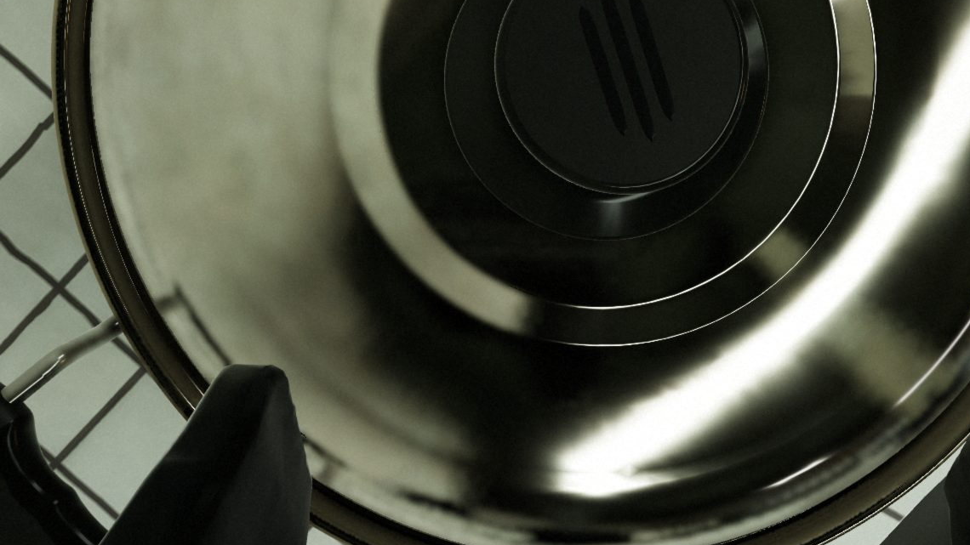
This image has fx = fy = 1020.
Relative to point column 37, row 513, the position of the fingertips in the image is higher.
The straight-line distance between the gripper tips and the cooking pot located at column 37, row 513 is 14.4 centimetres.
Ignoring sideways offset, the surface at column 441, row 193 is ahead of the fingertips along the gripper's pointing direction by 6.9 centimetres.
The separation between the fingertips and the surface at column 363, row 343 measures 8.8 centimetres.
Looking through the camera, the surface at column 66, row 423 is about 35.2 centimetres away.
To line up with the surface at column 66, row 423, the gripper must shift left.
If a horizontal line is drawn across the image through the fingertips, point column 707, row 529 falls below it.
